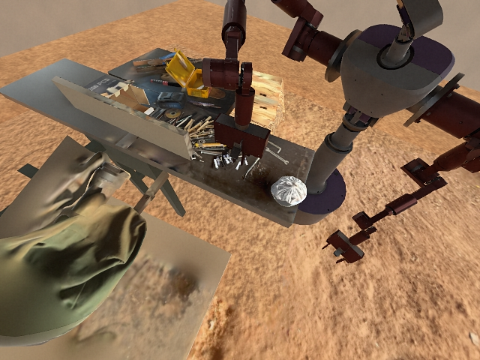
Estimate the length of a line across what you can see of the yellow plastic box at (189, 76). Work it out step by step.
Actual size ≈ 23.6 cm
Opposite edges: (172, 57), (207, 96)
Size in the image = sqrt((207 - 172)^2 + (96 - 57)^2) = 52 px
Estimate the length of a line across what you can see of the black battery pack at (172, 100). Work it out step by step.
Actual size ≈ 12.6 cm
Opposite edges: (157, 100), (186, 100)
Size in the image = 186 - 157 = 29 px
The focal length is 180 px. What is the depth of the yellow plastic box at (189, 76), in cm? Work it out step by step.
Depth = focal length * actual size / size in the image = 180 * 23.6 / 52 = 81.7 cm
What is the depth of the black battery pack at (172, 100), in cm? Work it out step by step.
Depth = focal length * actual size / size in the image = 180 * 12.6 / 29 = 78.2 cm
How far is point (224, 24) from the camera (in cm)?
41.6
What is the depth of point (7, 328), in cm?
41.4
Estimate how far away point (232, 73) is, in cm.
35.6
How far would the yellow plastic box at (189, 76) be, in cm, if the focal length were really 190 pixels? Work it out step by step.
Depth = focal length * actual size / size in the image = 190 * 23.6 / 52 = 86.2 cm
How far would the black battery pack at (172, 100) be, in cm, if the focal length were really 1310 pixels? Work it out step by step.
Depth = focal length * actual size / size in the image = 1310 * 12.6 / 29 = 569.2 cm
